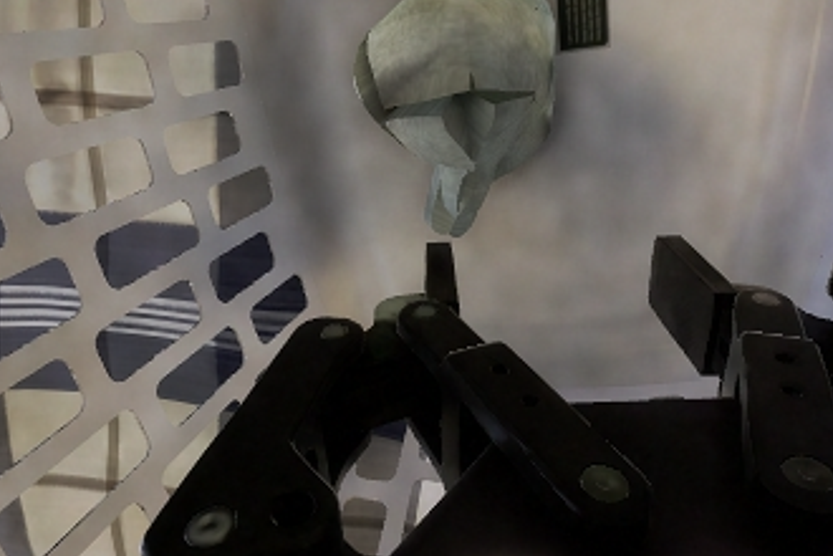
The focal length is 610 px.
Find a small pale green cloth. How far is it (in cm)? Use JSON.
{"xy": [483, 114], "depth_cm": 26.9}
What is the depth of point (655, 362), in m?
0.372
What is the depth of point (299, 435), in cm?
9.5
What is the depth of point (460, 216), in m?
0.292
